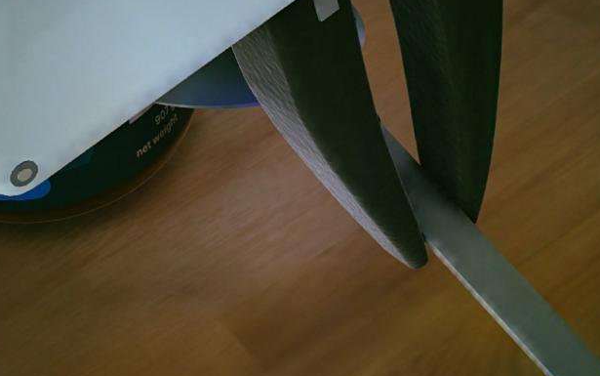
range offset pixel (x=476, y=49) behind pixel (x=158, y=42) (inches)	2.8
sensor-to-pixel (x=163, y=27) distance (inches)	12.8
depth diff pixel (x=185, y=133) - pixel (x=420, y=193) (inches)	11.1
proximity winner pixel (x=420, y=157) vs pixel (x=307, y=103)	pixel (x=307, y=103)
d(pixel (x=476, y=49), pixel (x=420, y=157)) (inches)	1.7
